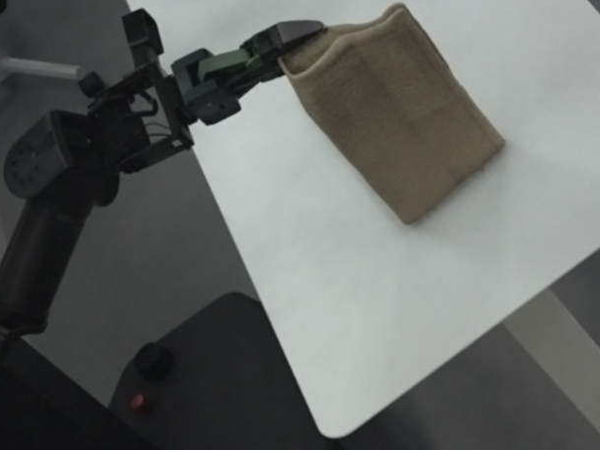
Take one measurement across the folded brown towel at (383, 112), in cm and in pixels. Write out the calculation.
Physical size ≈ 16.4 cm
Endpoints: (336, 148), (447, 64)
Size in pixels = √((447 − 336)² + (148 − 64)²) = 139 px
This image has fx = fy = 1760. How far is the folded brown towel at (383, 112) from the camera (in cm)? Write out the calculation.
Distance from the camera = focal length × physical size / size in pixels = 1760 × 16.4 / 139 = 207.7 cm
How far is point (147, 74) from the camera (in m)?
2.020
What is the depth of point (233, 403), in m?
2.988
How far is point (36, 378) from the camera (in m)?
2.741
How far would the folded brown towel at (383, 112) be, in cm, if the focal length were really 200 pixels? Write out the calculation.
Distance from the camera = focal length × physical size / size in pixels = 200 × 16.4 / 139 = 23.6 cm
